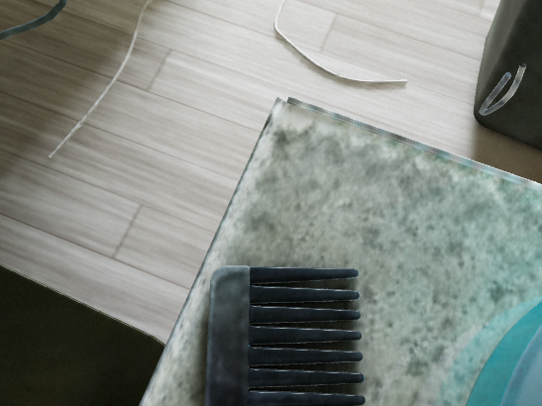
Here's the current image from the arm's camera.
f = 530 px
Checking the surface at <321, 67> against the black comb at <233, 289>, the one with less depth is the black comb at <233, 289>.
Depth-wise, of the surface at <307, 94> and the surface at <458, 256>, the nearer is the surface at <458, 256>.
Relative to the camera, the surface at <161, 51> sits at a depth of 4.1 ft.
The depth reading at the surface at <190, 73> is 4.0 ft.
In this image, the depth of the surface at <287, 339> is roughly 0.7 ft.
